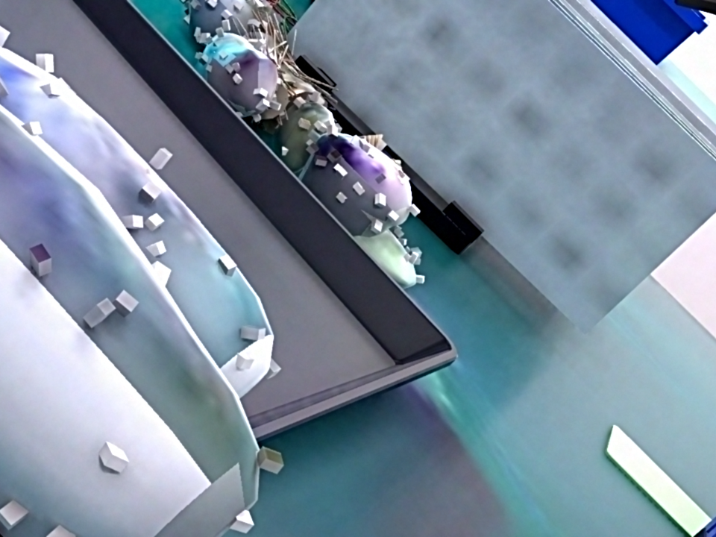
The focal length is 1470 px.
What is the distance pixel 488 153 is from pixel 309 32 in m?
0.131

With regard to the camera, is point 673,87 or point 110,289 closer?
point 110,289

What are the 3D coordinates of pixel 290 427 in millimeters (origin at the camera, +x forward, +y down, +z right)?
(490, 53, -23)

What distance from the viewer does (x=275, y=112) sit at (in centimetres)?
76.8

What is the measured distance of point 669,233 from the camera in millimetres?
850

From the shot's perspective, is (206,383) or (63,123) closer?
(206,383)

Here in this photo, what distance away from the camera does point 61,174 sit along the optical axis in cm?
35.4

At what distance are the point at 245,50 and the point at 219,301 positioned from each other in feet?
1.217

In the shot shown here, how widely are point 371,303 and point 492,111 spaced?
0.235 metres

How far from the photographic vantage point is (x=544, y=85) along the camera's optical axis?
84.8cm

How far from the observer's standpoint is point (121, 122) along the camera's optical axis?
63.6 centimetres

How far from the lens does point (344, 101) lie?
89.1 centimetres

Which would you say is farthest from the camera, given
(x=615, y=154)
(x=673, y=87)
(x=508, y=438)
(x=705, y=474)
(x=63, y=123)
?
(x=673, y=87)

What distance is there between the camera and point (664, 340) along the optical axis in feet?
3.716

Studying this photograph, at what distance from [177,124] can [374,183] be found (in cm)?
10.1

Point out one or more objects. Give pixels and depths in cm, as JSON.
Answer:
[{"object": "pale flat strip", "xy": [696, 520], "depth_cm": 82.4}]

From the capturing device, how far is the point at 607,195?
85.5 cm

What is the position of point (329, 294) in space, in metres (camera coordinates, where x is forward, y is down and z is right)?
(0.663, 0.012, -0.013)
